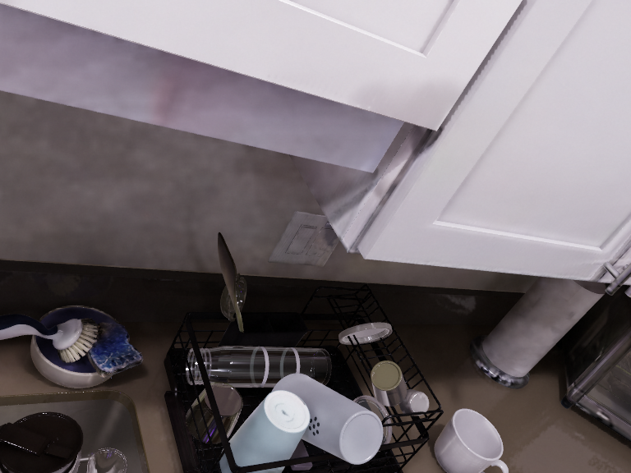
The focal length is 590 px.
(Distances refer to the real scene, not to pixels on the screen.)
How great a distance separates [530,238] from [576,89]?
204 millimetres

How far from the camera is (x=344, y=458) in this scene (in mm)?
760

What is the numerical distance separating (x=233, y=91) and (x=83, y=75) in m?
0.109

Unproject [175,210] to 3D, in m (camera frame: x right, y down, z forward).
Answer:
(-0.210, -0.039, 0.902)

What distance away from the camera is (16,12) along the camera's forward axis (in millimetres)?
375

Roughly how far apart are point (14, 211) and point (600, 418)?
128.6 centimetres

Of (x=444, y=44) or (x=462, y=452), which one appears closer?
(x=444, y=44)

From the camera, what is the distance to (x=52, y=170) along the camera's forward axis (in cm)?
78.0

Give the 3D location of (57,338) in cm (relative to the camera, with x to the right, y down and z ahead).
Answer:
(-36.3, 14.4, 85.1)

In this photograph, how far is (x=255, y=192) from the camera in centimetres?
94.0

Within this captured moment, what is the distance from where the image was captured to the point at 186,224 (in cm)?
92.9

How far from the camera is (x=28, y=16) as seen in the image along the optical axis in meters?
0.379

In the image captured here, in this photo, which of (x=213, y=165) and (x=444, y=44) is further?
(x=213, y=165)

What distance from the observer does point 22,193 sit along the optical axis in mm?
786

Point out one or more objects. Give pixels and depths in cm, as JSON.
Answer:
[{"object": "white paper towel roll", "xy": [545, 300], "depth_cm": 124.6}, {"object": "black dish rack", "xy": [384, 461], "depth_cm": 100.5}, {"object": "blue scrubber sponge", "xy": [108, 355], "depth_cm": 85.0}, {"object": "small cylindrical container", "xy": [382, 376], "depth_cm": 82.7}]

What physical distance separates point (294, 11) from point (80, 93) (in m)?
0.161

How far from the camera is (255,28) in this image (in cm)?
39.6

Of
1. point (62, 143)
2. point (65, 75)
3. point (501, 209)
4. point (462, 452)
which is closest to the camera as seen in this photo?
point (65, 75)
